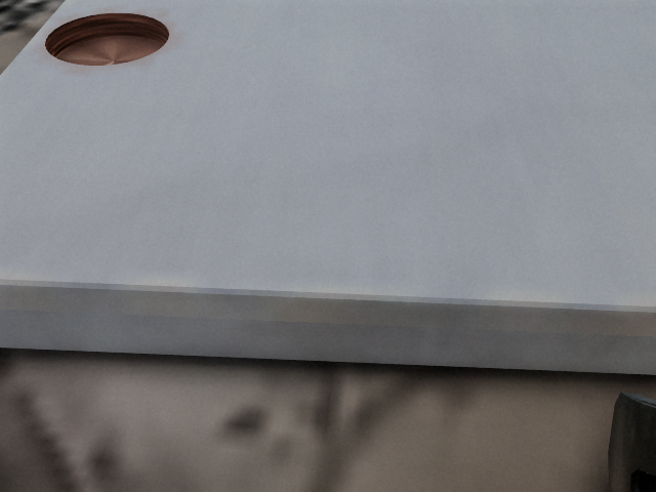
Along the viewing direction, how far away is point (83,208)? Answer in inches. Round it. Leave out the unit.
4
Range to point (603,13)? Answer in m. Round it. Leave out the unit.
0.18
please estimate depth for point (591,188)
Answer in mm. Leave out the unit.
120
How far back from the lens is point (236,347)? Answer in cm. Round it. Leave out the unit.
11
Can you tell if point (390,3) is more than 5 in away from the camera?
Yes
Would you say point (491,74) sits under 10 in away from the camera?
Yes
